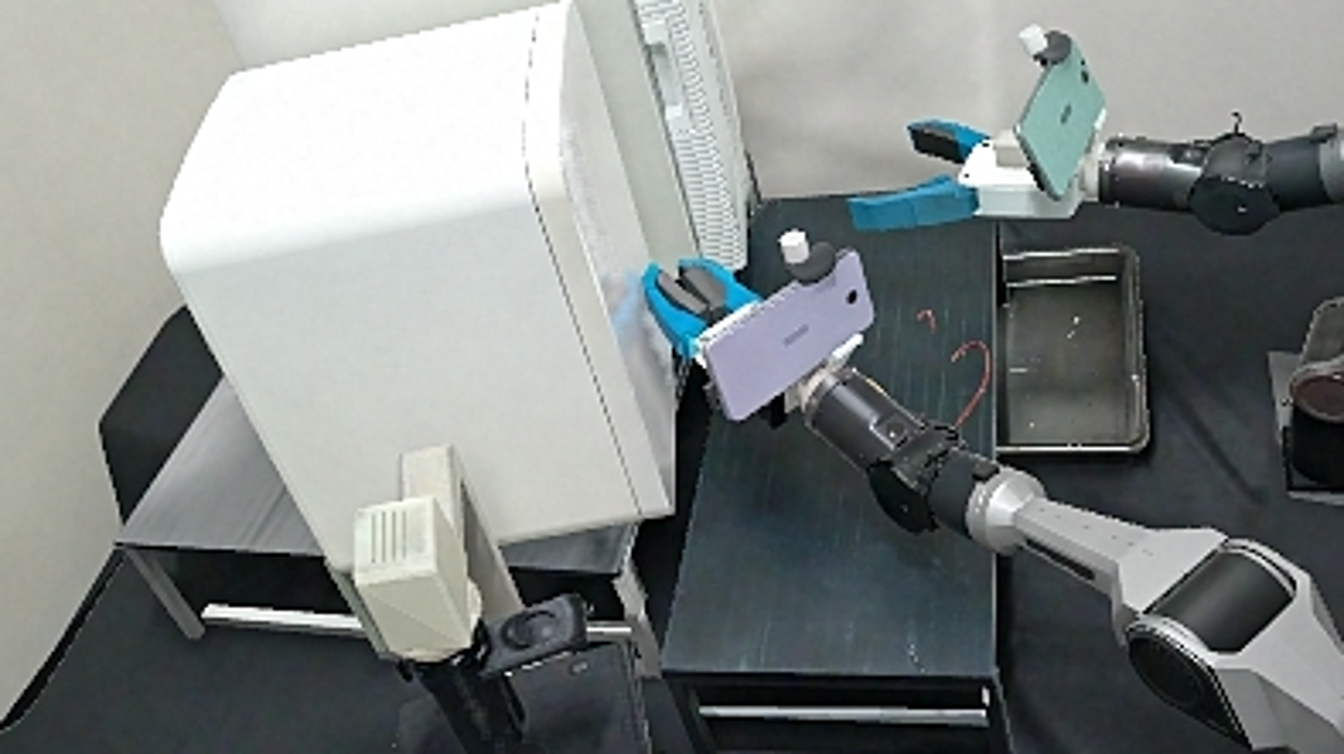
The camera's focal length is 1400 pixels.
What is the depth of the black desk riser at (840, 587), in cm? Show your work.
Real span ~ 24.8 cm
Edges: (675, 584), (995, 591)
Apparent span = sqrt((995 - 675)**2 + (591 - 584)**2) = 320 px
Distance from the camera = focal length * real span / apparent span = 1400 * 24.8 / 320 = 108.5 cm
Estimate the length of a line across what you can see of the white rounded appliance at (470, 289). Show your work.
Real span ~ 36.7 cm
Edges: (208, 347), (647, 251)
Apparent span = sqrt((647 - 208)**2 + (347 - 251)**2) = 449 px
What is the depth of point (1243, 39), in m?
1.444
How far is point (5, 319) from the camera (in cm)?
157.6
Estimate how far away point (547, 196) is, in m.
0.942
